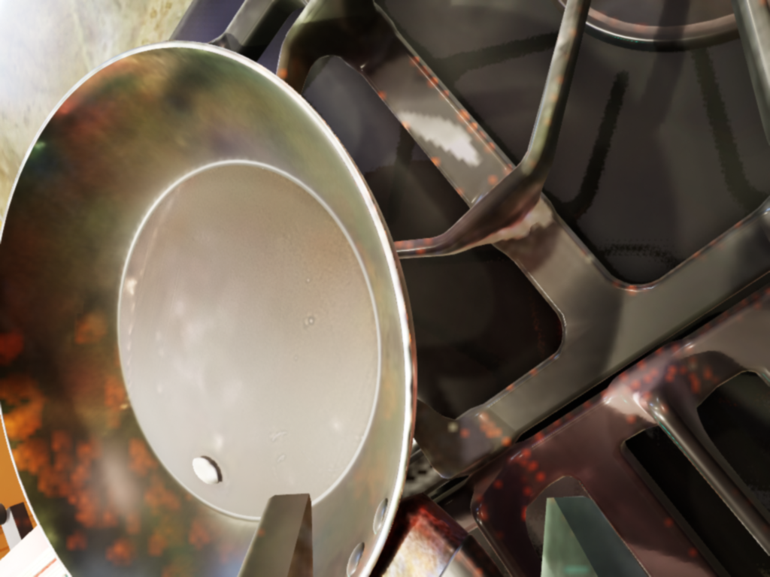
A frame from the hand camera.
Q: tcp to the grate at pixel <602, 308> along the approach axis, how far
Measure in mm.
A: About 90 mm
Q: Quick one: lateral offset from the jaws to the grate at pixel <602, 308>, in mm?
A: Right 64 mm
Q: Please find the distance between pixel <522, 107> and the gripper's fingertips. Measure in mm.
A: About 173 mm
Q: you're the gripper. is pixel <228, 264> less than 90 mm from your fingertips?
A: No
Q: Tell me whether pixel <235, 313> is left or right of the end effector.
A: Left
